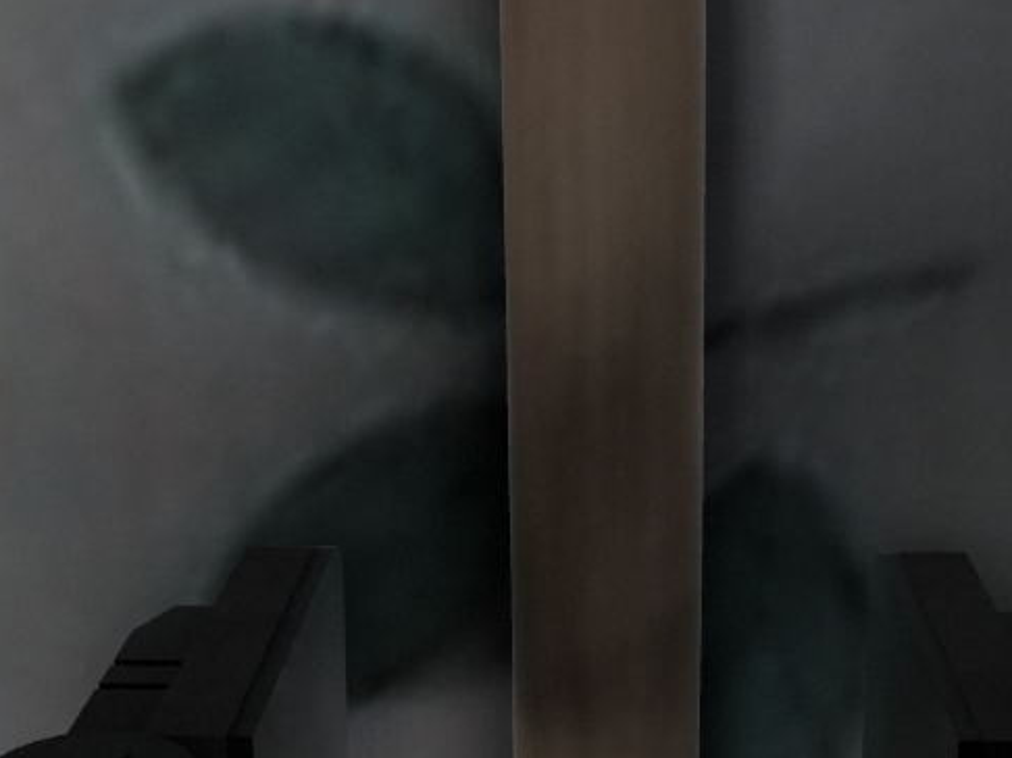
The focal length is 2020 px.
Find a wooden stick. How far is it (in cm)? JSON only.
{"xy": [606, 1], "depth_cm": 14.3}
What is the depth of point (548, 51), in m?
0.145
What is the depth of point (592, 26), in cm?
14.4
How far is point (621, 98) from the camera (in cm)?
14.5
